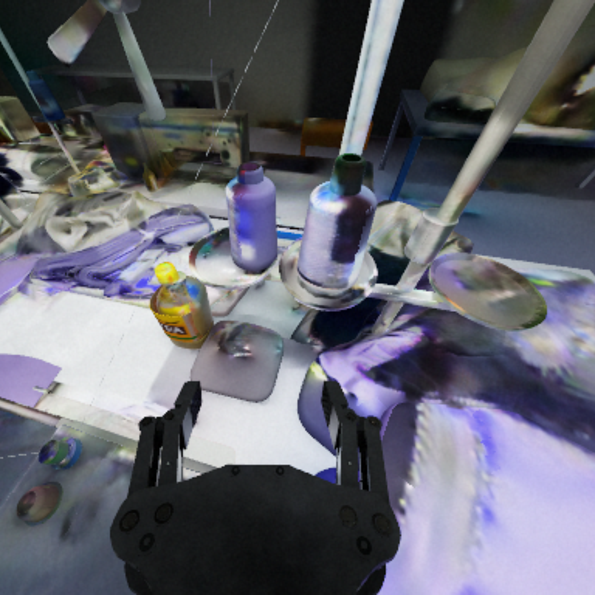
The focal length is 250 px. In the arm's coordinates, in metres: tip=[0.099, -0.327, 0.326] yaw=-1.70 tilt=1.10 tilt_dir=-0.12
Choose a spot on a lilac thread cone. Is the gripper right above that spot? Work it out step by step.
Lilac thread cone: at (251, 242)
Going straight down, the gripper lands at: (267, 462)
Error right in the picture ≈ -0.015 m
Error up in the picture ≈ 0.179 m
Picture right, in the arm's axes = (cos(yaw), sin(yaw)) = (cos(-1.70), sin(-1.70)) = (-0.129, -0.992)
Picture up, in the arm's axes = (-sin(yaw), cos(yaw)) = (0.992, -0.129)
Move = error right · picture right + error up · picture up = -0.015 · (-0.129, -0.992) + 0.179 · (0.992, -0.129) = (0.180, -0.008) m
Target = tip + move = (0.099, -0.327) + (0.180, -0.008) = (0.279, -0.335) m
Length of the move = √(0.180² + (-0.008)²) = 0.180 m
Lined up (within 0.02 m)? 0.180 ≥ 0.02, so no
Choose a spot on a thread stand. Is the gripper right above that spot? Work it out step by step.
Thread stand: at (460, 285)
Going straight down, the gripper lands at: (267, 462)
Error right in the picture ≈ 0.246 m
Error up in the picture ≈ 0.159 m
Picture right, in the arm's axes = (cos(yaw), sin(yaw)) = (cos(-1.70), sin(-1.70)) = (-0.129, -0.992)
Picture up, in the arm's axes = (-sin(yaw), cos(yaw)) = (0.992, -0.129)
Move = error right · picture right + error up · picture up = 0.246 · (-0.129, -0.992) + 0.159 · (0.992, -0.129) = (0.126, -0.265) m
Target = tip + move = (0.099, -0.327) + (0.126, -0.265) = (0.225, -0.592) m
Length of the move = √(0.126² + (-0.265)²) = 0.293 m
Lined up (within 0.02 m)? 0.293 ≥ 0.02, so no
